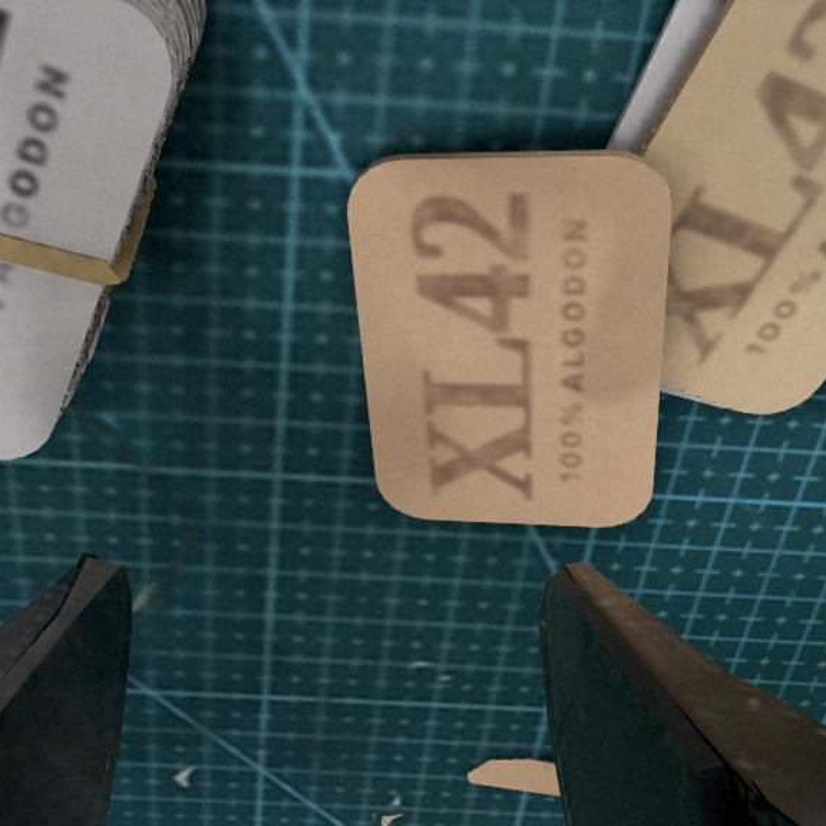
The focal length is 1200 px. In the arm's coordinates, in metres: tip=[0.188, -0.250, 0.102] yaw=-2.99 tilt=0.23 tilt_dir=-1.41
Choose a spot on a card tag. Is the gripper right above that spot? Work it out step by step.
Card tag: pixel (644, 96)
Going straight down, the gripper lands at: (329, 381)
Gap right in the picture: about 0.037 m
Gap up in the picture: about 0.044 m
Picture right, in the arm's axes = (cos(yaw), sin(yaw)) = (cos(-2.99), sin(-2.99)) = (-0.989, -0.151)
Picture up, in the arm's axes = (-sin(yaw), cos(yaw)) = (0.151, -0.989)
Move = gap right * picture right + gap up * picture up = 0.037 * (-0.989, -0.151) + 0.044 * (0.151, -0.989) = (-0.030, -0.049) m
New position = tip + move = (0.188, -0.250) + (-0.030, -0.049) = (0.158, -0.299) m
Distance to move = sqrt((-0.030)^2 + (-0.049)^2) = 0.057 m
Lined up (within 0.02 m)? 0.057 >= 0.02, so no
